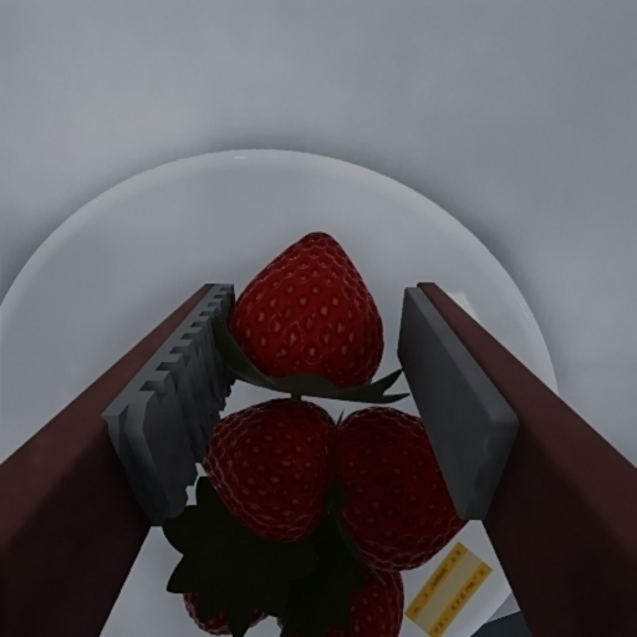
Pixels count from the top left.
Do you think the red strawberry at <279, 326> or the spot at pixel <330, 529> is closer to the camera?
the red strawberry at <279, 326>
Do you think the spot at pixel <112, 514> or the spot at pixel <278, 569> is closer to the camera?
the spot at pixel <112, 514>
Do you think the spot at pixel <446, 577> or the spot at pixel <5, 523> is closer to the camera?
the spot at pixel <5, 523>
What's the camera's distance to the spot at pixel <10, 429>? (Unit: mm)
85 millimetres
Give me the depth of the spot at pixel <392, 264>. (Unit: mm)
79 millimetres
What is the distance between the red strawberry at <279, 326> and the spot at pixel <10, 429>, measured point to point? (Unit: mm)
87 millimetres
